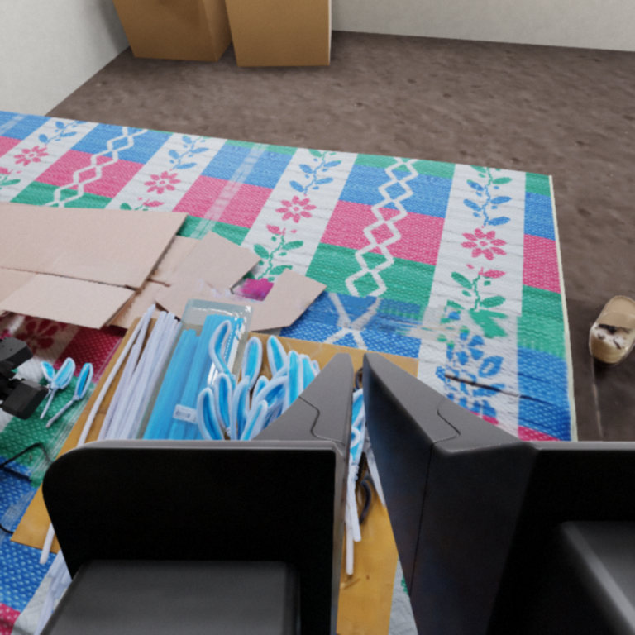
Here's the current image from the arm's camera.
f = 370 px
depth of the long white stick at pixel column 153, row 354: 0.50 m.
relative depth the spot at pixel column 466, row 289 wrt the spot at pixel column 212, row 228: -0.16 m.
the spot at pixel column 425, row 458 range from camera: 0.06 m.
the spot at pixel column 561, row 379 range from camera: 0.74 m.
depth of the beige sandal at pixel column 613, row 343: 0.98 m.
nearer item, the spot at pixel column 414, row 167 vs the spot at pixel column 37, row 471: The spot at pixel column 37, row 471.
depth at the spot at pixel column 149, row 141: 1.27 m.
